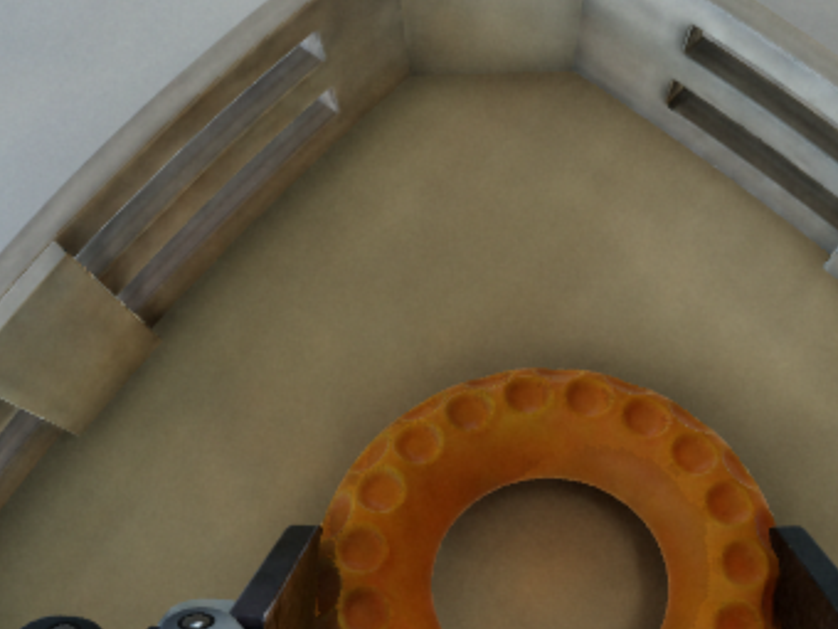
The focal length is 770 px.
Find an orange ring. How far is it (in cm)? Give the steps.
Location: (728, 571)
Opposite edges: (318, 573), (778, 558)
Span in pixels = √((778 - 318)² + (573 - 558)²) = 460 px
Actual span ≈ 8.2 cm
Depth = focal length · actual span / span in pixels = 770 · 8.2 / 460 = 13.7 cm
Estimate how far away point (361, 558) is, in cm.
13.1
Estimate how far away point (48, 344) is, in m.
0.14
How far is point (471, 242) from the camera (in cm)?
18.2
